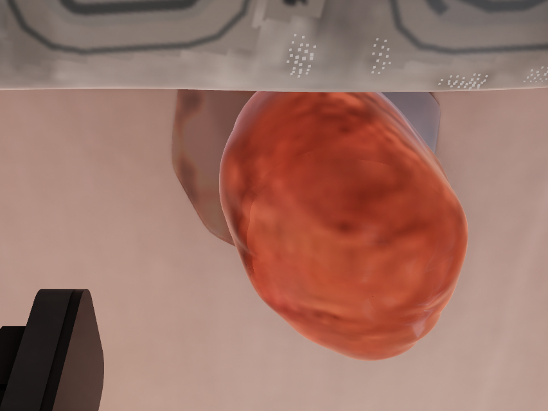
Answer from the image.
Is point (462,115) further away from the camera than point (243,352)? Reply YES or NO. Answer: NO.
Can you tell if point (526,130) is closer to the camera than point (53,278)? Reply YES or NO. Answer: YES.
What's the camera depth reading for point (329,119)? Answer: 0.189 m.
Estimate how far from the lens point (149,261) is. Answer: 0.268 m.
